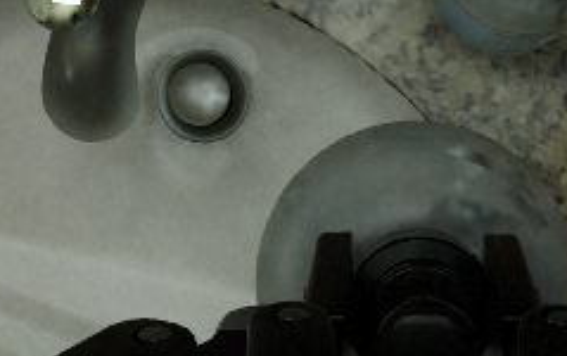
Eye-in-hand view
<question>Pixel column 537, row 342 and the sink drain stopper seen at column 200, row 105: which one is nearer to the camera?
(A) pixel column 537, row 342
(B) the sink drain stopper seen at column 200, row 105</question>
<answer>(A) pixel column 537, row 342</answer>
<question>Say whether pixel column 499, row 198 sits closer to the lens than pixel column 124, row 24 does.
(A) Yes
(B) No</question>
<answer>(A) Yes</answer>
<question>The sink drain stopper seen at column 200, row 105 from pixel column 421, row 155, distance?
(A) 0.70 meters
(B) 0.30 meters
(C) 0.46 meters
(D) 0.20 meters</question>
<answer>(C) 0.46 meters</answer>
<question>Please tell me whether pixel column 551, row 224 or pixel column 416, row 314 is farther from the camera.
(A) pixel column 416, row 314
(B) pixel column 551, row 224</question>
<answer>(B) pixel column 551, row 224</answer>
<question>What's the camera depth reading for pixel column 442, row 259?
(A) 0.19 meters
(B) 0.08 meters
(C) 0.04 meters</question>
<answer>(A) 0.19 meters</answer>
